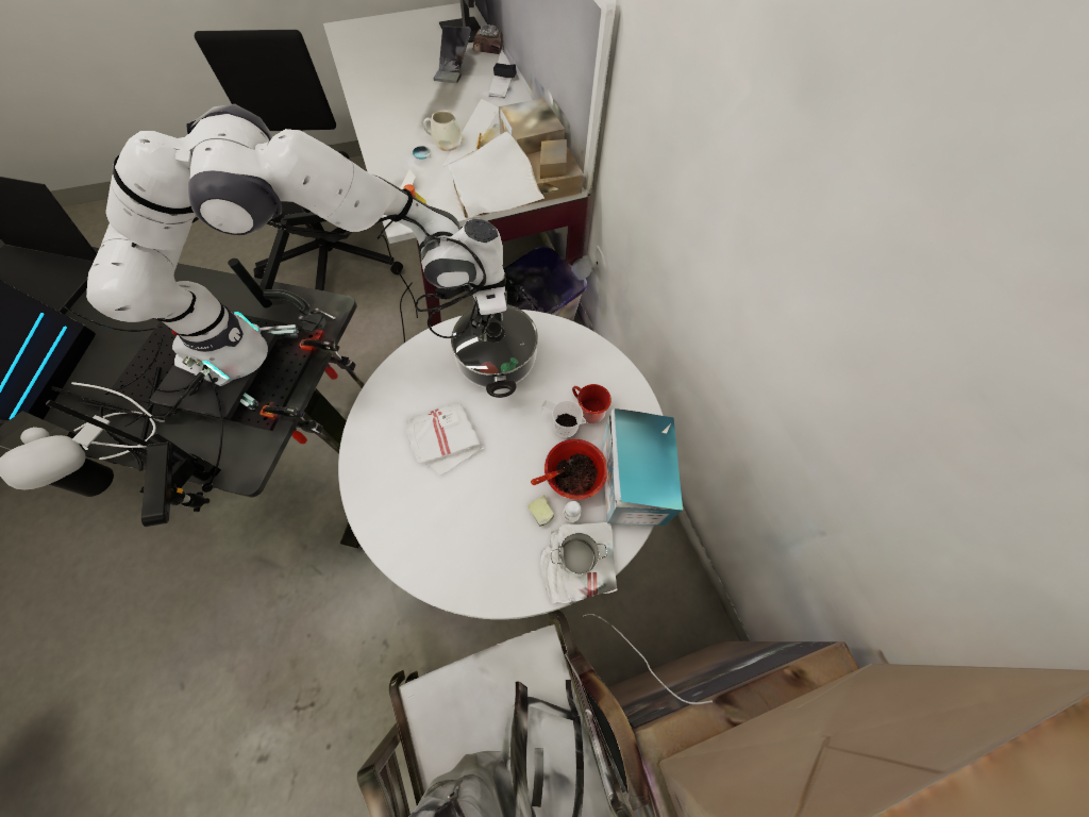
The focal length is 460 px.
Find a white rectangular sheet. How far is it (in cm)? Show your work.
Pixel: (517, 184)
Endpoints: (507, 131), (523, 205)
Size in pixels = √((523 − 507)² + (205 − 131)²) = 76 px
True size ≈ 26.8 cm
Depth = focal length × true size ÷ size in pixels = 460 × 26.8 ÷ 76 = 162.2 cm
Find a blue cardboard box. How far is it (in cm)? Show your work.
Pixel: (644, 448)
Endpoints: (638, 411), (645, 525)
Size in pixels = √((645 − 638)² + (525 − 411)²) = 114 px
True size ≈ 28.7 cm
Depth = focal length × true size ÷ size in pixels = 460 × 28.7 ÷ 114 = 115.8 cm
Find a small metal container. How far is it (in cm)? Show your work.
Pixel: (580, 551)
Endpoints: (564, 538), (592, 569)
Size in pixels = √((592 − 564)² + (569 − 538)²) = 42 px
True size ≈ 9.9 cm
Depth = focal length × true size ÷ size in pixels = 460 × 9.9 ÷ 42 = 108.4 cm
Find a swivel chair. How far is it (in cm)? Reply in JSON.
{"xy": [278, 74], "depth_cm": 192.4}
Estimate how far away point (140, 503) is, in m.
1.925
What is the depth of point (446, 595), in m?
1.100
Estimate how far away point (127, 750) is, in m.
1.553
